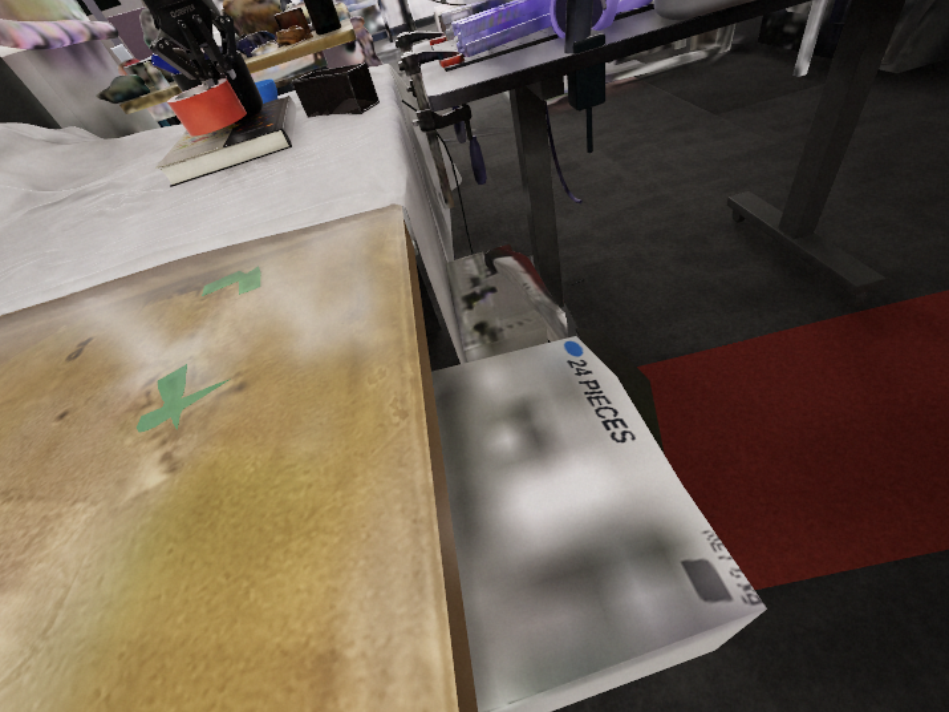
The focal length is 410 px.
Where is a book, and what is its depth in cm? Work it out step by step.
Location: (230, 149)
Opposite edges: (158, 165), (295, 119)
Span in pixels = sqrt((295 - 158)**2 + (165 - 119)**2) = 145 px
Actual span ~ 24.6 cm
Distance = focal length * actual span / span in pixels = 410 * 24.6 / 145 = 69.6 cm
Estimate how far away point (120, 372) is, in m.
0.343
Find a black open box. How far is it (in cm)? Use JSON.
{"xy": [357, 84], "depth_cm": 72.9}
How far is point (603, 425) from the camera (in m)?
0.515
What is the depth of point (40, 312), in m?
0.460
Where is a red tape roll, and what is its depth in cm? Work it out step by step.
Location: (210, 113)
Opposite edges: (180, 121), (234, 94)
Span in pixels = sqrt((234 - 180)**2 + (121 - 94)**2) = 60 px
Actual span ~ 9.5 cm
Distance = focal length * actual span / span in pixels = 410 * 9.5 / 60 = 64.9 cm
